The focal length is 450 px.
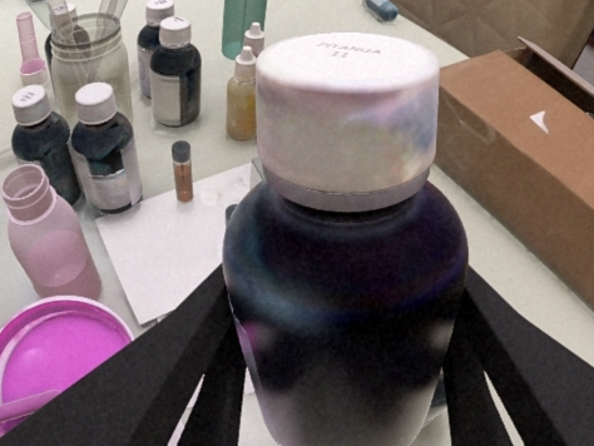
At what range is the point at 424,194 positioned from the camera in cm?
7.7

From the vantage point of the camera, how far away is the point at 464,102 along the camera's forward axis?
1.212 ft

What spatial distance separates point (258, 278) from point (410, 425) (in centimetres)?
5.6

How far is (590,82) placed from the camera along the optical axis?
122.9cm

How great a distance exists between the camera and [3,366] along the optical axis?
0.202 m

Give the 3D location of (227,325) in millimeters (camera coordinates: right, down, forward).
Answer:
(-15, 21, 92)

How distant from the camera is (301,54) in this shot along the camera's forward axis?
6.4 cm

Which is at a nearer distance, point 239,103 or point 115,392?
point 115,392

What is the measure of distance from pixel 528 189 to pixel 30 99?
39.2 cm

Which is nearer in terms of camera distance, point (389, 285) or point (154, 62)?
point (389, 285)

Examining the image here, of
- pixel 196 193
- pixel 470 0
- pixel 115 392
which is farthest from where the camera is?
pixel 470 0

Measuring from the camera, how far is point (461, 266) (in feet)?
0.244

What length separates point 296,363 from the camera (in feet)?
0.248

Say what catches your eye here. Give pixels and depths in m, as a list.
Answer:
- open pink bottle [46, 261]: 0.232 m
- dark bottle [105, 158]: 0.298 m

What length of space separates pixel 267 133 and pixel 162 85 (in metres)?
0.354

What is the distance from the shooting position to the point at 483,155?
1.219 ft

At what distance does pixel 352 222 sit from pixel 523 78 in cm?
42.7

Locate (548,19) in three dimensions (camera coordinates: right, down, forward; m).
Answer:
(0.360, -0.299, 0.542)
